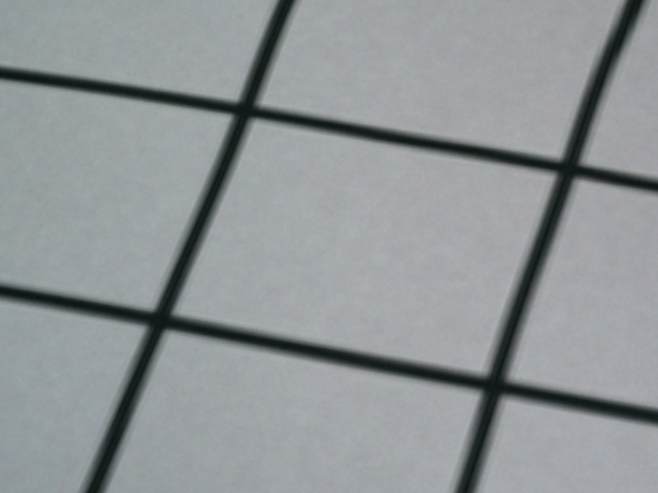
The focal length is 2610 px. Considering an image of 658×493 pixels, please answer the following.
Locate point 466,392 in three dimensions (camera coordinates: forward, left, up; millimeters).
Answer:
(325, -17, -18)

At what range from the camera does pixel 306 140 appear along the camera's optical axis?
0.356 meters

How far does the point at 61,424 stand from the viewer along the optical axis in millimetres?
331

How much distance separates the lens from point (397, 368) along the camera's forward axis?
329 mm

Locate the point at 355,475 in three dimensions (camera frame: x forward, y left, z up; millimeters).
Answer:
(320, -3, -28)

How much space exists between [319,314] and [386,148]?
0.095 ft

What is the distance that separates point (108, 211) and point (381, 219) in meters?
0.037

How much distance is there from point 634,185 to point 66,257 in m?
0.076

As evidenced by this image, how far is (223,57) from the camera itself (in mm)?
367

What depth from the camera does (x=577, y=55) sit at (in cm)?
35.9

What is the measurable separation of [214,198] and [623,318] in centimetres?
5.9

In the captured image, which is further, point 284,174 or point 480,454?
point 284,174

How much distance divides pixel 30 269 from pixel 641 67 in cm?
8.7

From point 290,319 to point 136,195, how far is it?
3.2cm

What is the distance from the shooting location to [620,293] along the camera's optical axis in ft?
1.089

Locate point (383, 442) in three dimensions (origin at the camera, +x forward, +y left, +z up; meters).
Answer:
(0.322, -0.007, -0.024)

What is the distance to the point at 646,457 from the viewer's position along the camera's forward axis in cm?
31.5

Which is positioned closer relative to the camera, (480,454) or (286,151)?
(480,454)

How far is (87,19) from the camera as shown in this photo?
0.376 m

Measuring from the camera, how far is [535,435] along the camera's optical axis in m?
0.320
